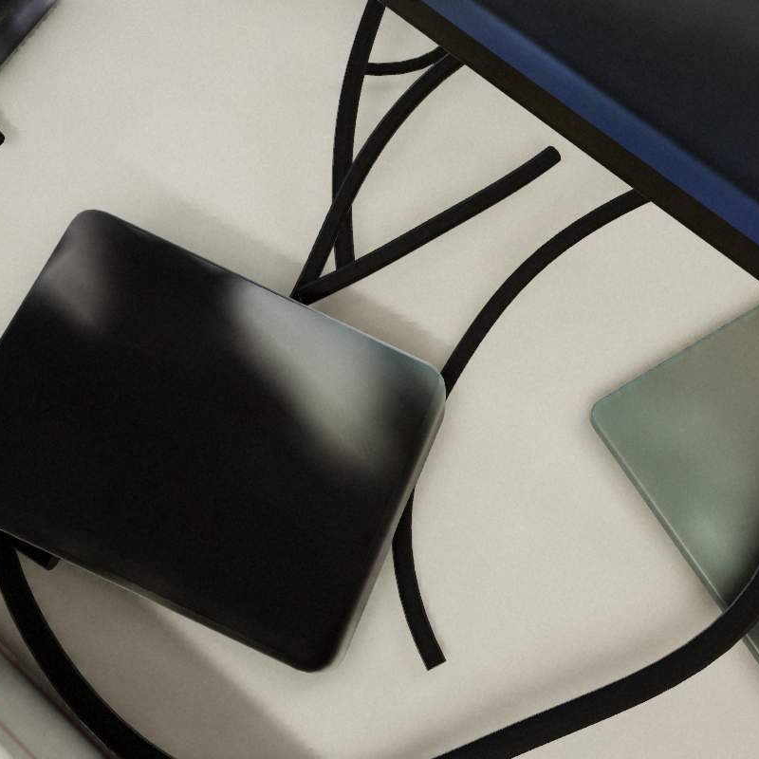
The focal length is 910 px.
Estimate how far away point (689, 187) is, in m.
0.149
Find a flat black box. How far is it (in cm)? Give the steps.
Pixel: (266, 509)
Endpoints: (121, 587), (264, 285)
Size in the image = sqrt((264 - 121)^2 + (587 - 285)^2) = 334 px
Actual size: about 8.4 cm
Distance from the camera = focal length * actual size / size in the image = 910 * 8.4 / 334 = 22.9 cm
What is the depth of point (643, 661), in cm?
23.6
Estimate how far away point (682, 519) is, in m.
0.242
